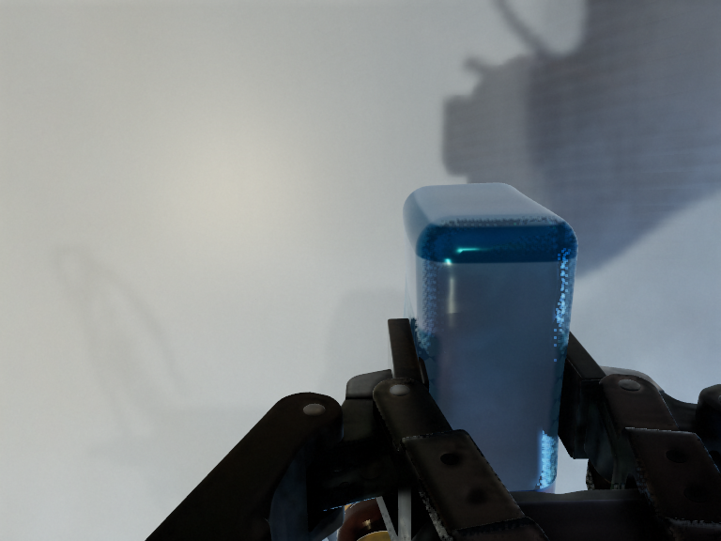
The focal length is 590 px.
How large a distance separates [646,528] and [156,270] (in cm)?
30.2

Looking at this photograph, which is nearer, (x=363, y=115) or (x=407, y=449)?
(x=407, y=449)

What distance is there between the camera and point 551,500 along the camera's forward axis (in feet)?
0.315

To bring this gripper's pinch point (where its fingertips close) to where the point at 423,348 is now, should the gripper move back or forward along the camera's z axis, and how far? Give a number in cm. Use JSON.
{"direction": "back", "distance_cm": 3.0}

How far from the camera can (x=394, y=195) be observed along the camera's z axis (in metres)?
0.328

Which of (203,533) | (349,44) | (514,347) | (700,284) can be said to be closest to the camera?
(203,533)

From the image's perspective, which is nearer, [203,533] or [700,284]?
[203,533]

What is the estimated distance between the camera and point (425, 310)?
137mm

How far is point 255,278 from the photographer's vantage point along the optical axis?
0.342 metres

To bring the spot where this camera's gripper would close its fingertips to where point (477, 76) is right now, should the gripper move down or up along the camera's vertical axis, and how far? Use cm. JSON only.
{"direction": "up", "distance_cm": 12.4}

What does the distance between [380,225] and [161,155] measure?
12.6 centimetres

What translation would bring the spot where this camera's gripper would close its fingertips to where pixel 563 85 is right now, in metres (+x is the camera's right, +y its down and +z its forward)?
(0.075, -0.120, 0.140)

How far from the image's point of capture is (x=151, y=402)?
1.204 ft

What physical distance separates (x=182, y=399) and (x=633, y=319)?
0.278 m

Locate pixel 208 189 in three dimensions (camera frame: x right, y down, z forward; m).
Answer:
(-0.084, -0.045, 0.326)

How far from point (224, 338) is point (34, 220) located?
12.5 centimetres

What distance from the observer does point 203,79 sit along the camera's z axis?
0.309 meters

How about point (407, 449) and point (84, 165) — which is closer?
point (407, 449)

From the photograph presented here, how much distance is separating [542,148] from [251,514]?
278mm

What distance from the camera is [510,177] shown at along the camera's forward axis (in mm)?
325

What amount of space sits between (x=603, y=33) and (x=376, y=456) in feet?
0.893

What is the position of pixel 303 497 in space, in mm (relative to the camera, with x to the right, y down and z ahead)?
(-11, 42, 110)

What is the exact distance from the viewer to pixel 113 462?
38.0 centimetres

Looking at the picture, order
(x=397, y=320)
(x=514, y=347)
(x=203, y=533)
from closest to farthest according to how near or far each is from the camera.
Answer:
(x=203, y=533)
(x=514, y=347)
(x=397, y=320)

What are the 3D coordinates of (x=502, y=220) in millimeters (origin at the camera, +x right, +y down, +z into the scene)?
(32, -11, 132)

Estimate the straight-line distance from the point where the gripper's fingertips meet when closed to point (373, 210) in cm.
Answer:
17.1

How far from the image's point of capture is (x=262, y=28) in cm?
30.1
